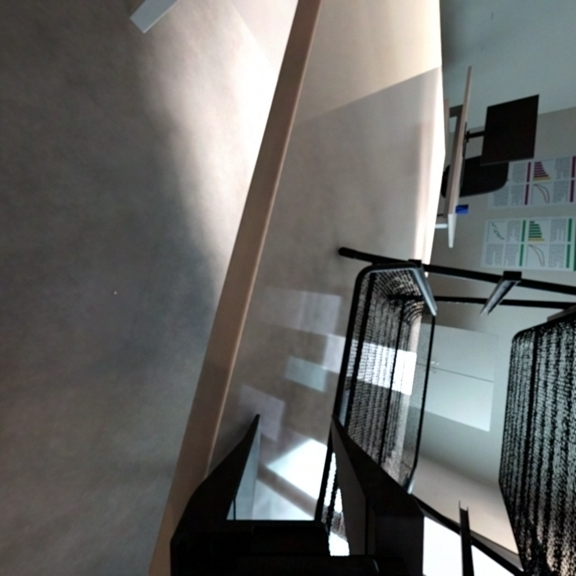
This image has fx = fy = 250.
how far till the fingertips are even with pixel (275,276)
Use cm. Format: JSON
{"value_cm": 1.0}

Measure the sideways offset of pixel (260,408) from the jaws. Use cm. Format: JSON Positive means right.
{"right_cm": -2.6}

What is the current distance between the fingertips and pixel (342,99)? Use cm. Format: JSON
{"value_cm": 29.0}

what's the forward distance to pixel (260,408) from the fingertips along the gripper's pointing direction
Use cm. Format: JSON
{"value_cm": 0.6}

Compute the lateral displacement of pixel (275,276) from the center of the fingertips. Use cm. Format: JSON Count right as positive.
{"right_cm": -1.5}

